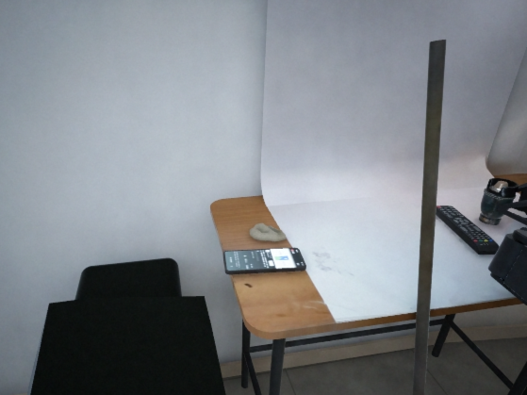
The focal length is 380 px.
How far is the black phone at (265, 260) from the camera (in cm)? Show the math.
Physical size ≈ 16.2 cm
Edge pixels: (223, 263), (303, 258)
Size in the image = √((303 - 223)² + (263 - 258)²) = 80 px
Distance from the camera = focal length × physical size / size in the image = 380 × 16.2 / 80 = 77.0 cm
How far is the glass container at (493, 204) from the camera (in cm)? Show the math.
Physical size ≈ 11.0 cm
Edge pixels: (484, 223), (506, 179)
Size in the image = √((506 - 484)² + (223 - 179)²) = 49 px
Distance from the camera = focal length × physical size / size in the image = 380 × 11.0 / 49 = 85.3 cm
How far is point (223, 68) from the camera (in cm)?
87.3
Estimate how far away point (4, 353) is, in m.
1.17
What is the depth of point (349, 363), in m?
1.44
